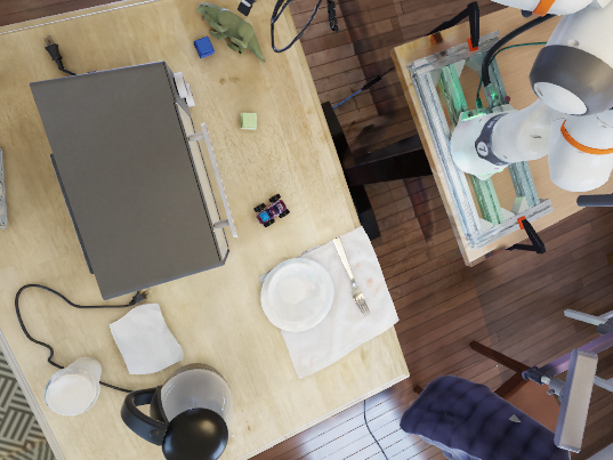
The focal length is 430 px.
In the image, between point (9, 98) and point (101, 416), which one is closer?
point (9, 98)

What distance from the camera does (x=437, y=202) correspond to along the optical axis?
6.929 ft

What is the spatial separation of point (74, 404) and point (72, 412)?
0.01 metres

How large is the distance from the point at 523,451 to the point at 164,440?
0.99 meters

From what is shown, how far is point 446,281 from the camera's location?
214.7 cm

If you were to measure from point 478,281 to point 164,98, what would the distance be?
191.2cm

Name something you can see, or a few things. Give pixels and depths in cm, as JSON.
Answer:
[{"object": "toy monster truck", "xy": [269, 210], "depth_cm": 94.1}, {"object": "white bowl", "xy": [301, 282], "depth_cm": 100.8}, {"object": "white cloth", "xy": [360, 255], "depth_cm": 104.6}, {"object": "dark grey toaster oven", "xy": [119, 160], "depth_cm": 71.7}, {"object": "green toy dinosaur", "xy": [226, 22], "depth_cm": 90.6}, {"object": "glass electric kettle", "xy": [196, 434], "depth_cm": 75.6}]

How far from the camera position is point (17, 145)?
862 millimetres

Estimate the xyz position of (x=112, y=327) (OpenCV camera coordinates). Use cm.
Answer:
(-39.5, 19.9, 89.6)

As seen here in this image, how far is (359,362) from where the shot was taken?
1.07 metres

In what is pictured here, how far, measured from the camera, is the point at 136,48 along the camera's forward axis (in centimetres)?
90.5

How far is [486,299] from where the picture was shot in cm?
221.2

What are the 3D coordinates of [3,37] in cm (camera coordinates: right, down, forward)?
(-56.8, -36.3, 84.8)

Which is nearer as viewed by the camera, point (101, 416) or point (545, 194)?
point (101, 416)

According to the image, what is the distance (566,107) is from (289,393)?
2.704 feet

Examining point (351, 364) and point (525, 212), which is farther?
point (525, 212)

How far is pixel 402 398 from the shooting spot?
83.32 inches

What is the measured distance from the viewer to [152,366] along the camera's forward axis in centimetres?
92.6
